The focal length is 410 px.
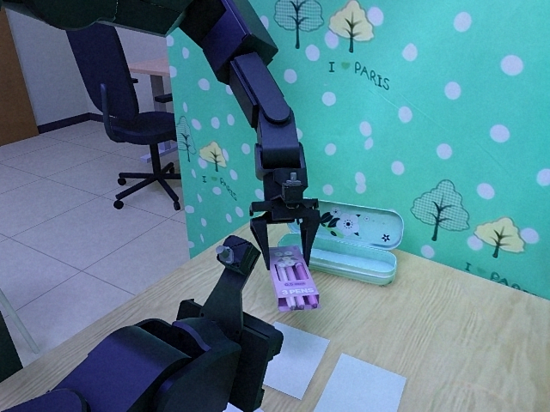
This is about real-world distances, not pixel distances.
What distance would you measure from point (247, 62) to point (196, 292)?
1.304ft

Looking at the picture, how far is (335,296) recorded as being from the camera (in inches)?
26.88

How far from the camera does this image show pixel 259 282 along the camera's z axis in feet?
2.35

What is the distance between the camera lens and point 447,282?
71.6cm

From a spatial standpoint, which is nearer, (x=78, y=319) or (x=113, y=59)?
(x=78, y=319)

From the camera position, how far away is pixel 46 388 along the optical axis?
522mm

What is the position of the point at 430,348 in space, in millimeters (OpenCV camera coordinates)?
(224, 204, 584)

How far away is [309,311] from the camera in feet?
2.14

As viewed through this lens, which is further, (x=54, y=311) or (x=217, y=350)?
(x=54, y=311)

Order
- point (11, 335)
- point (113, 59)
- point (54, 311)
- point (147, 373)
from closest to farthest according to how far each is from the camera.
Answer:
point (147, 373), point (11, 335), point (54, 311), point (113, 59)

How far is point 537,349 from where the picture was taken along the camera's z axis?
58.2 cm

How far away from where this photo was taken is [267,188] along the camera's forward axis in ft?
2.05

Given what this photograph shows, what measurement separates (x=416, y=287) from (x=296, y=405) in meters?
0.31

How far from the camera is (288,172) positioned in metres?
0.61

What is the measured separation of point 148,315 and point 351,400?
0.33 meters

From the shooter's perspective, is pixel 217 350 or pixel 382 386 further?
pixel 382 386

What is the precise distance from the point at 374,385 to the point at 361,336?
86mm

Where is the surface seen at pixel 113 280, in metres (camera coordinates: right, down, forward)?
(-0.753, 0.347, 1.903)

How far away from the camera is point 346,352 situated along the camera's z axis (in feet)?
1.89

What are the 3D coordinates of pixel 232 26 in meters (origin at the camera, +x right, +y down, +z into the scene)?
(-0.072, -0.304, 0.687)

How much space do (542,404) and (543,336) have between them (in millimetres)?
133

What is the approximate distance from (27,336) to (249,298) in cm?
120.8

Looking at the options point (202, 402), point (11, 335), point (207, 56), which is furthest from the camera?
point (11, 335)
